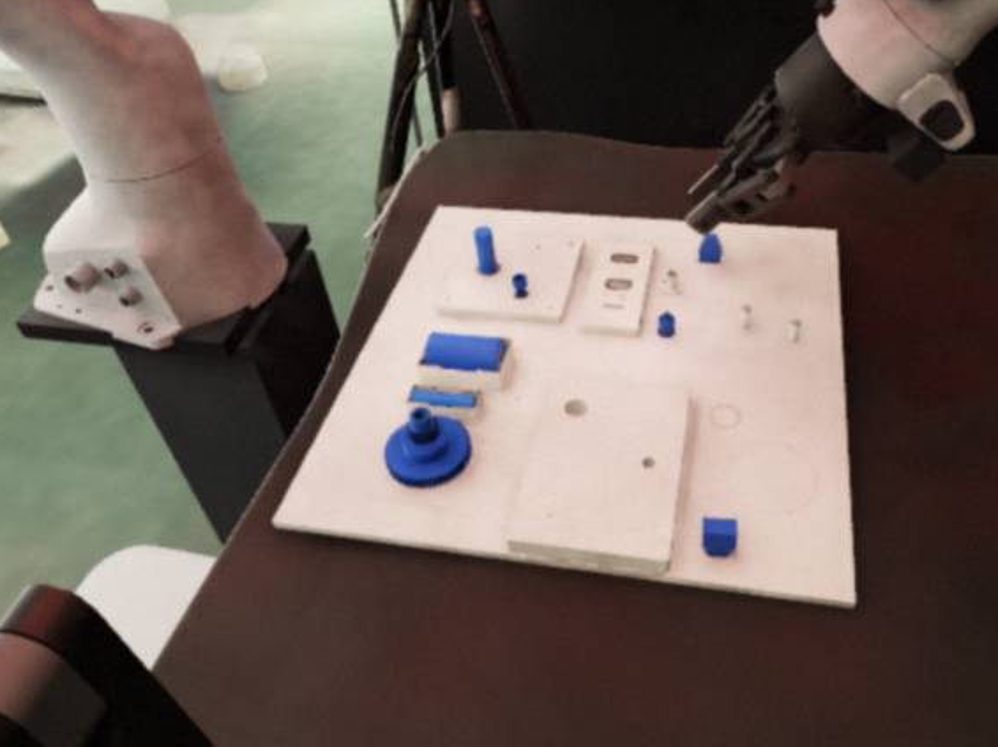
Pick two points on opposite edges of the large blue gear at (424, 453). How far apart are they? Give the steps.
Real span ≈ 6.1 cm
Endpoints: (387, 465), (469, 440)
Apparent span = √((469 − 387)² + (465 − 440)²) = 86 px
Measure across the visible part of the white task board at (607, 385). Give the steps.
Real span ≈ 38.4 cm
Endpoints: (360, 351), (845, 419)
Apparent span = √((845 − 360)² + (419 − 351)²) = 490 px
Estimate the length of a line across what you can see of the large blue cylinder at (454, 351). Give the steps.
Real span ≈ 6.0 cm
Endpoints: (426, 349), (503, 355)
Apparent span = √((503 − 426)² + (355 − 349)²) = 77 px
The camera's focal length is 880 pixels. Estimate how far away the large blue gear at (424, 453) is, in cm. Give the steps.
Depth = focal length × real span / apparent span = 880 × 6.1 / 86 = 62.4 cm
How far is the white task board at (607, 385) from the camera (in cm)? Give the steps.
Depth = focal length × real span / apparent span = 880 × 38.4 / 490 = 69.0 cm
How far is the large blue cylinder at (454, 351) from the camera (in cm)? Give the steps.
Depth = focal length × real span / apparent span = 880 × 6.0 / 77 = 68.6 cm
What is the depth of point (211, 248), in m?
0.73
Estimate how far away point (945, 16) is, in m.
0.54
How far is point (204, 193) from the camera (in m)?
0.71
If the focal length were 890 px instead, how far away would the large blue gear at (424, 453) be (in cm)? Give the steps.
Depth = focal length × real span / apparent span = 890 × 6.1 / 86 = 63.1 cm
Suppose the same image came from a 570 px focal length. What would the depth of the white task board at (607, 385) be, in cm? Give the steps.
Depth = focal length × real span / apparent span = 570 × 38.4 / 490 = 44.7 cm
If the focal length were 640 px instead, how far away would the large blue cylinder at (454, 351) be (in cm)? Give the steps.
Depth = focal length × real span / apparent span = 640 × 6.0 / 77 = 49.9 cm
